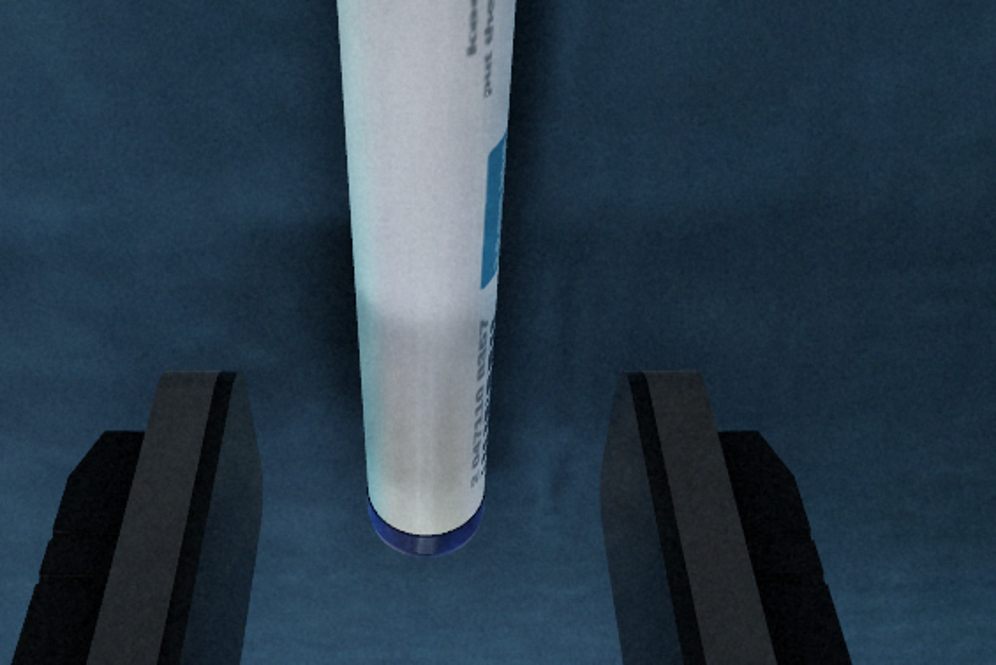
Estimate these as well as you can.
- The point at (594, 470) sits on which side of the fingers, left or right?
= right
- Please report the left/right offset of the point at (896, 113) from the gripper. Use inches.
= right by 1.7
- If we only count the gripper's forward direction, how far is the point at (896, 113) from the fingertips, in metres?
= 0.025
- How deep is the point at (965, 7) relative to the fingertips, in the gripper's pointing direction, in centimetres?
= 2.5
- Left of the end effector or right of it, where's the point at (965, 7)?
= right
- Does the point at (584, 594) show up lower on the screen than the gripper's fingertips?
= yes
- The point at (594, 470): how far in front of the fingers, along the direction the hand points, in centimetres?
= 2.5
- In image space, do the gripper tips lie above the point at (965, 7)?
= no
